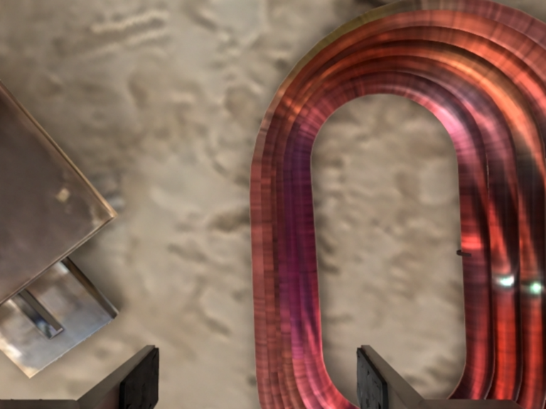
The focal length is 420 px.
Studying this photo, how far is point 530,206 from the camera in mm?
226

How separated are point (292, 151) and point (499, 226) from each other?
0.390 ft

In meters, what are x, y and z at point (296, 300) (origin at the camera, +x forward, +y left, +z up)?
(0.244, -0.014, -0.055)

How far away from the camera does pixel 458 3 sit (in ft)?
0.743

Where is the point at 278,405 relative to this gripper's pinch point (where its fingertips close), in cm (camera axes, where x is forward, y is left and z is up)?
(6.0, -1.0, -4.2)

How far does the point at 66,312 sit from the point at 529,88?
11.57 inches

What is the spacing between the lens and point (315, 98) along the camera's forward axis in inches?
9.29

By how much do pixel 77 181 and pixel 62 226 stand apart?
28mm

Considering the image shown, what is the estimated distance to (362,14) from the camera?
0.770ft

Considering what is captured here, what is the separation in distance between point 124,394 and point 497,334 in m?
0.195

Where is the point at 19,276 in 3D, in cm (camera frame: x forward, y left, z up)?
(24.9, 14.9, -4.2)

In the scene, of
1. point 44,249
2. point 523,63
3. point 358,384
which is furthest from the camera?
point 44,249

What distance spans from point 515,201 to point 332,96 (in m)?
0.113

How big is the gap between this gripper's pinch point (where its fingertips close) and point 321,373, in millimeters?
71

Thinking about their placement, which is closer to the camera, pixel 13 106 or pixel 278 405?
pixel 13 106

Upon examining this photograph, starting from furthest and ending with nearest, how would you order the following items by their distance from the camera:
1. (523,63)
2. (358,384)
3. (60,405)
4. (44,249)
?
(44,249), (523,63), (358,384), (60,405)

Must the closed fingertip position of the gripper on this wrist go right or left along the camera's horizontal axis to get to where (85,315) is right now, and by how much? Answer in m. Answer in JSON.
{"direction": "left", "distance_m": 0.109}

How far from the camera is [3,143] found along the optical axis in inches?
9.05

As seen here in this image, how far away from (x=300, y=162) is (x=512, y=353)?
156 millimetres

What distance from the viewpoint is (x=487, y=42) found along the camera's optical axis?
225mm

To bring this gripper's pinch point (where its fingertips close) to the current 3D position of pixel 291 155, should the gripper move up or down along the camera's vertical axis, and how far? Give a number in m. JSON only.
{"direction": "up", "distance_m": 0.103}

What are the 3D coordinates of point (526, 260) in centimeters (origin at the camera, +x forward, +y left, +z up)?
(22.9, -13.7, -3.1)

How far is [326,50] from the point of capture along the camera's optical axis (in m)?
0.235

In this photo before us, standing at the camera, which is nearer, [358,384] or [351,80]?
[358,384]

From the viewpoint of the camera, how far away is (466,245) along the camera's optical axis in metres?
0.233

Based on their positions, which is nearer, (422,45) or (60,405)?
(60,405)

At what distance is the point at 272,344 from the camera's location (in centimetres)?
24.7
